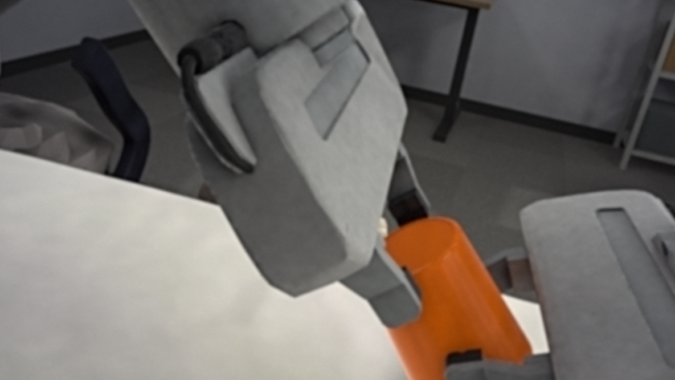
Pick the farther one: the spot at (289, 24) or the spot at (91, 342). the spot at (91, 342)
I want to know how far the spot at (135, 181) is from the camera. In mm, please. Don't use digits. one thousand one hundred eighty-nine millimetres
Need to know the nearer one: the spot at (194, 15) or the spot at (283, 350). the spot at (194, 15)
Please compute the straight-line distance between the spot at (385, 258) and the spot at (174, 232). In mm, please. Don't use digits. four hundred eighty-seven millimetres
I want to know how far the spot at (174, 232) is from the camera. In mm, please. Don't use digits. seven hundred millimetres
